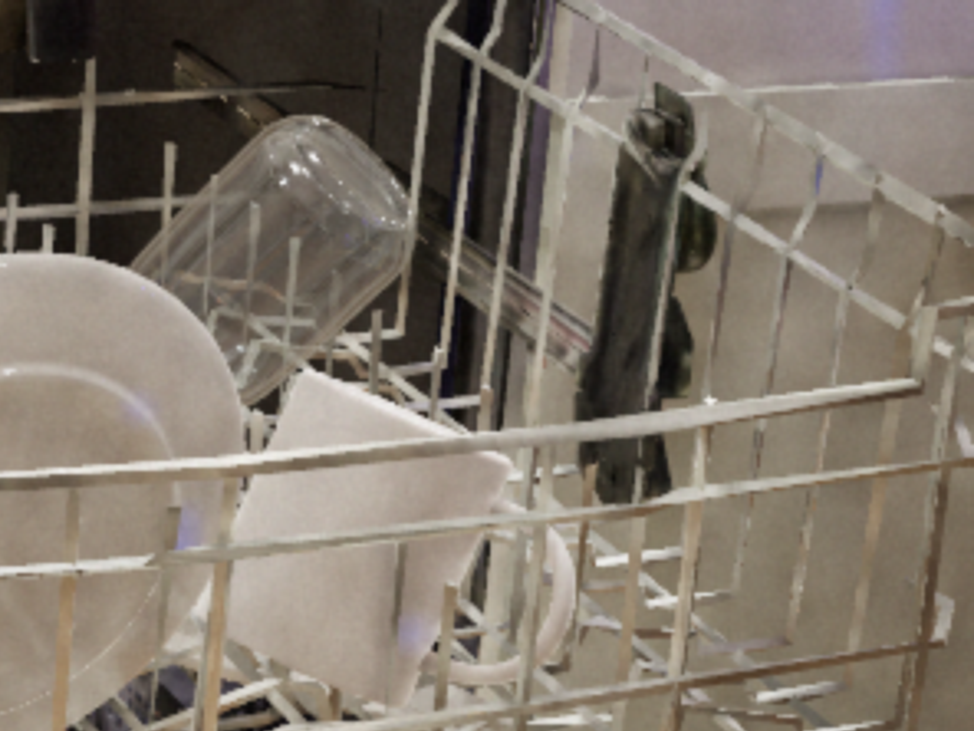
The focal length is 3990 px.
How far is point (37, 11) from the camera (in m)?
1.216
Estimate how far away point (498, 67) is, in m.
1.695
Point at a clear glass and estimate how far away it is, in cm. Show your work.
Location: (301, 248)
Endpoints: (214, 179), (347, 322)
Size in pixels = √((347 - 214)² + (322 - 179)²) = 195 px
Real size ≈ 7.5 cm
Depth = focal length · real size / size in pixels = 3990 · 7.5 / 195 = 153.5 cm
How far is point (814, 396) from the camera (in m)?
1.323
